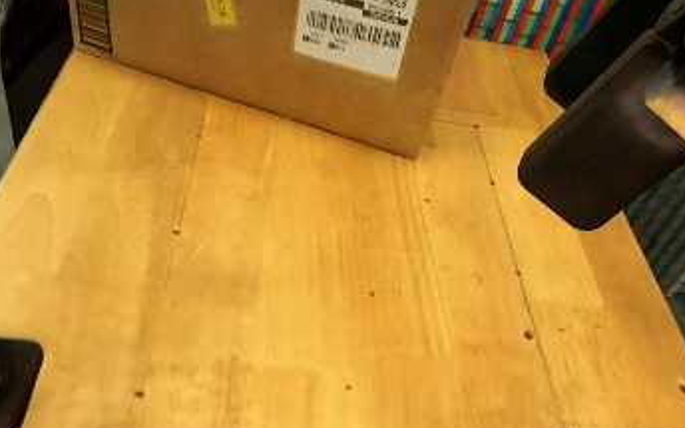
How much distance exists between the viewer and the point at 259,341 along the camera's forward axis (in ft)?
1.513

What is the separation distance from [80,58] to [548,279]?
0.532 meters

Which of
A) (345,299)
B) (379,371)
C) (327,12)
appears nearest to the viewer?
(379,371)

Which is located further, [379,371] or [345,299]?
[345,299]

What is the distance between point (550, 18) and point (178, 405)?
1.009 m

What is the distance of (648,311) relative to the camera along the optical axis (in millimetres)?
567

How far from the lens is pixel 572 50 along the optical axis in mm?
157

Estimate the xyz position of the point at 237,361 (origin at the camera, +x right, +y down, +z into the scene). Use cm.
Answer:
(-7.5, 10.6, 44.5)

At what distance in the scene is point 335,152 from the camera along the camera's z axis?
0.650 metres

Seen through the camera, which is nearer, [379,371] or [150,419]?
[150,419]

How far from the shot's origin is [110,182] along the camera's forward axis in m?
0.554

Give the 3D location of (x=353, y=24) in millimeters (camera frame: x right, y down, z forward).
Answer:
(10, -170, 578)

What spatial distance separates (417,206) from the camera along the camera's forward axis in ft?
2.010

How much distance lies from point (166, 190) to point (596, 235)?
0.421 metres

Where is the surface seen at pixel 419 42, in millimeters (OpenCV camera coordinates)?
(69, -154, 577)

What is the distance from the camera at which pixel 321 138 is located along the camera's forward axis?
663mm

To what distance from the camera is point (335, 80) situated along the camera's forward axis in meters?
0.621

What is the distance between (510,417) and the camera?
1.492 feet

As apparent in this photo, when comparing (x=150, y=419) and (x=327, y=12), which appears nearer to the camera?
(x=150, y=419)

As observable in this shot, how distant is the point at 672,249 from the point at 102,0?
54.18 inches

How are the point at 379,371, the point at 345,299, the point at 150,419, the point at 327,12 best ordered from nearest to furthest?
the point at 150,419
the point at 379,371
the point at 345,299
the point at 327,12

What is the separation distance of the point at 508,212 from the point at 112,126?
39.8cm

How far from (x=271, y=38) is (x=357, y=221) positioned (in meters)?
0.194
